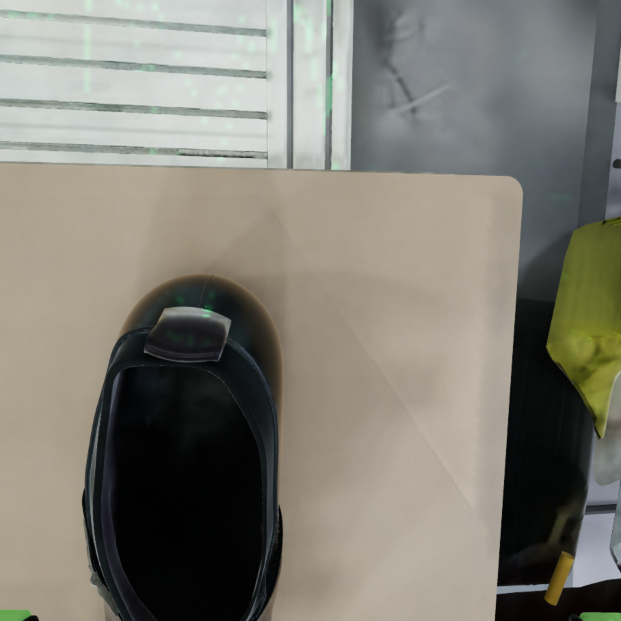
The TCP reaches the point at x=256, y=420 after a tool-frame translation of 2 centimeters to the left, 1 centimeter up and 7 centimeters forward.
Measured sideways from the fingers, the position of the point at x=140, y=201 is 9 centimeters to the left.
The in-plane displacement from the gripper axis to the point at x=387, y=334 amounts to 4 centimeters to the right and 3 centimeters up.
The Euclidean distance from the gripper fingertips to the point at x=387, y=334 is 18 centimeters.
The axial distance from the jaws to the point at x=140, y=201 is 15 centimeters.
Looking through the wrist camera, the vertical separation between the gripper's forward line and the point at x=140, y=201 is 10 centimeters up.
